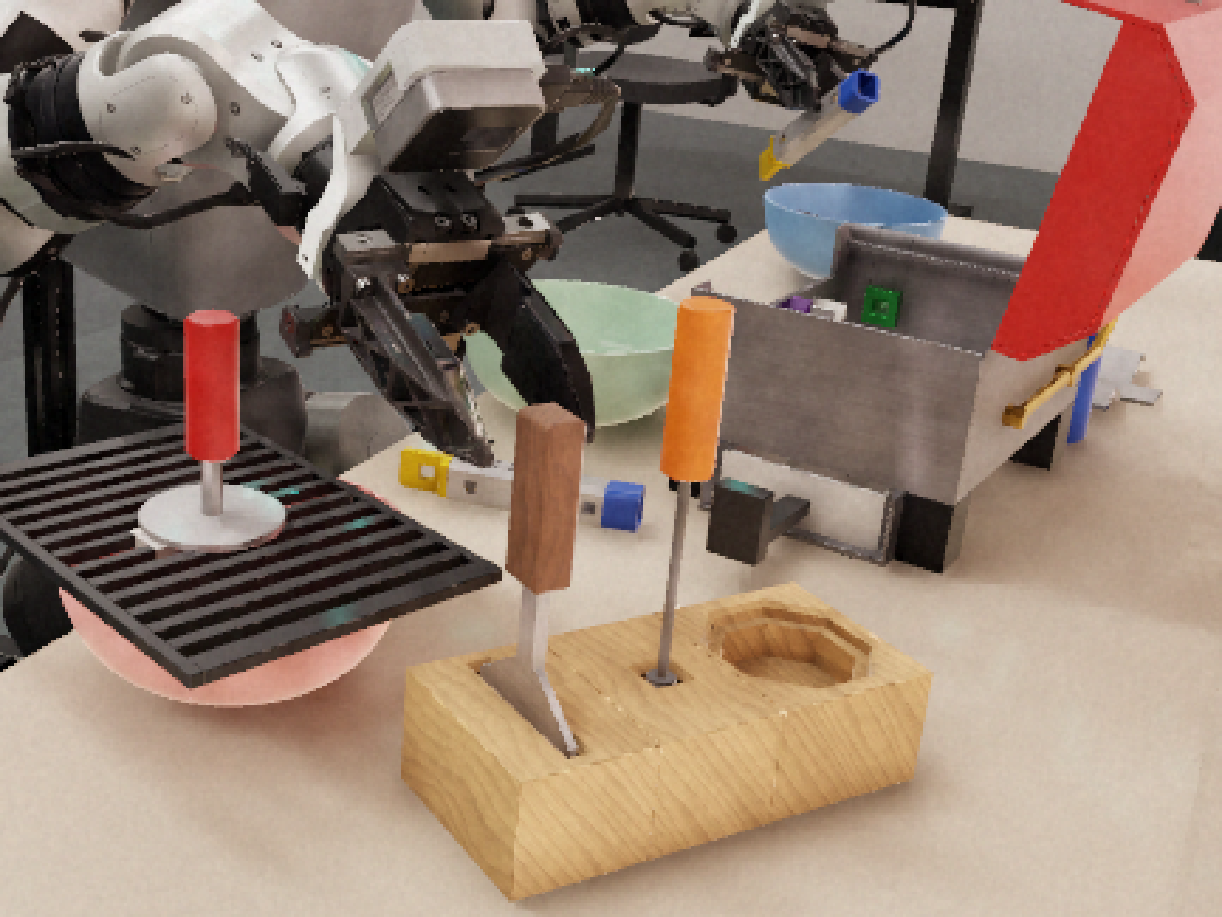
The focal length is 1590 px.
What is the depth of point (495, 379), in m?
0.822
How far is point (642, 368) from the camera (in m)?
0.798
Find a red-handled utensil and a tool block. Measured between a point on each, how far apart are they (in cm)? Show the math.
Red-handled utensil: pixel (176, 520), depth ≈ 55.8 cm
Tool block: pixel (769, 670), depth ≈ 56.6 cm
Difference in the image plane ≈ 21.6 cm
Depth difference = 56.6 - 55.8 = 0.8 cm
Total distance = sqrt(difference in the image plane^2 + depth difference^2) = sqrt(21.6^2 + 0.8^2) = 21.6 cm
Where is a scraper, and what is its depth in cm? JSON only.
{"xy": [531, 557], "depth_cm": 46.8}
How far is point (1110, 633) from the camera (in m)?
0.659
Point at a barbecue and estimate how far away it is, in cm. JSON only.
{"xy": [850, 390], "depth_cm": 70.0}
